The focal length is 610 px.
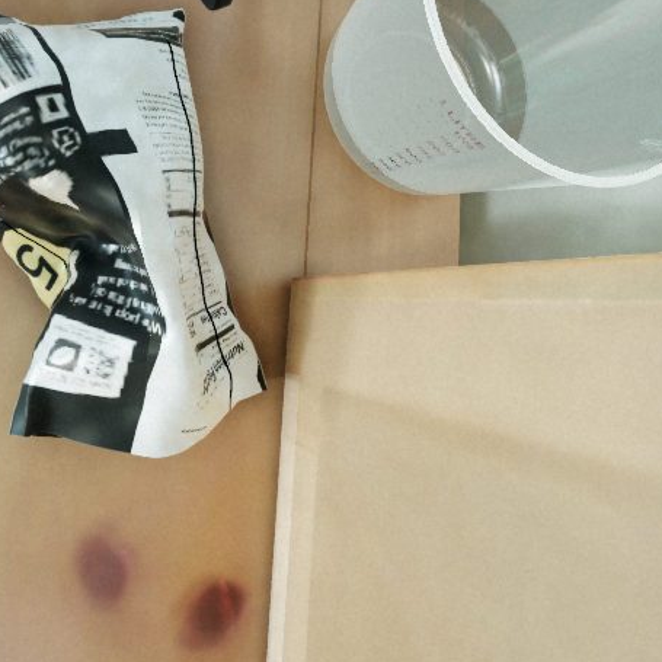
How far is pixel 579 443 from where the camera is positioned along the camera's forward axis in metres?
0.140

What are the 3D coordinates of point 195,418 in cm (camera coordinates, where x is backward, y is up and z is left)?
(-21.7, -3.0, 4.8)

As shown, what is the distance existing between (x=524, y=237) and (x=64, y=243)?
0.231 m

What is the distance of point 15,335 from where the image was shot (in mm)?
246

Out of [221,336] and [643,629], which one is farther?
[221,336]

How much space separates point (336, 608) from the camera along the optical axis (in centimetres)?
23.4

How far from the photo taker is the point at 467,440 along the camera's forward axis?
0.172m

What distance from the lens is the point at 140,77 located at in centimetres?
20.2

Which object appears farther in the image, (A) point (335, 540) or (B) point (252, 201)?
(B) point (252, 201)

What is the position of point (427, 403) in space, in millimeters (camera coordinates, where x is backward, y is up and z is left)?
(-189, -20, -28)

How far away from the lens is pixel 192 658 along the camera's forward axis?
282mm

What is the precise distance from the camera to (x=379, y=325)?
0.703ft

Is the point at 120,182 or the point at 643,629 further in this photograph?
the point at 120,182

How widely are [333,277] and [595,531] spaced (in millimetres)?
138

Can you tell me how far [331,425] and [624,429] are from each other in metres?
0.129

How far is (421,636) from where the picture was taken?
189 mm

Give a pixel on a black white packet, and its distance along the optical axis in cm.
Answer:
[117,357], 19.7 cm

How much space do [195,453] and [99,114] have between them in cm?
15.5
